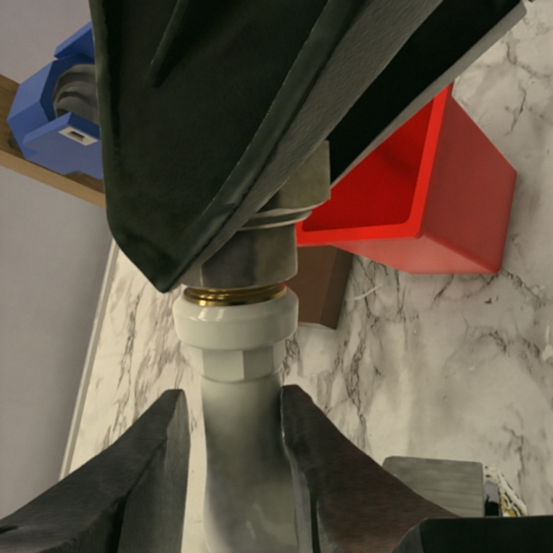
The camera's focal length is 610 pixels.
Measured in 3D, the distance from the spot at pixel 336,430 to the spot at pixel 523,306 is 0.258 m.
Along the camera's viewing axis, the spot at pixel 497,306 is 0.345 m out.
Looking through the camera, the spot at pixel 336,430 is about 0.108 m away.
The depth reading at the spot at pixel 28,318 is 0.682 m.
